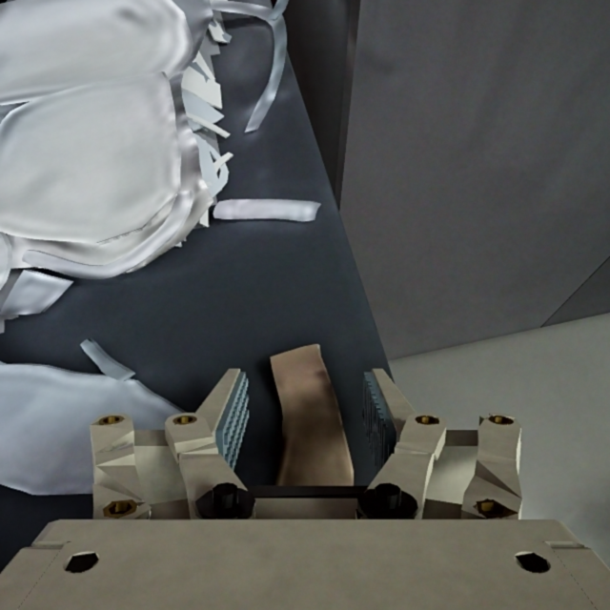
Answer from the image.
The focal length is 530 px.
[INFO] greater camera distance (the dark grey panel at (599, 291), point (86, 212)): the dark grey panel at (599, 291)
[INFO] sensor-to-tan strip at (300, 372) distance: 21.3 centimetres
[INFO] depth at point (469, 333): 100.1 centimetres
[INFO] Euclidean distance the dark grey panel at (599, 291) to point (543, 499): 38.2 centimetres
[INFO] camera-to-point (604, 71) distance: 46.0 centimetres
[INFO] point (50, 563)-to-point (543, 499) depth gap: 85.5 centimetres
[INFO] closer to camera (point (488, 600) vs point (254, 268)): point (488, 600)
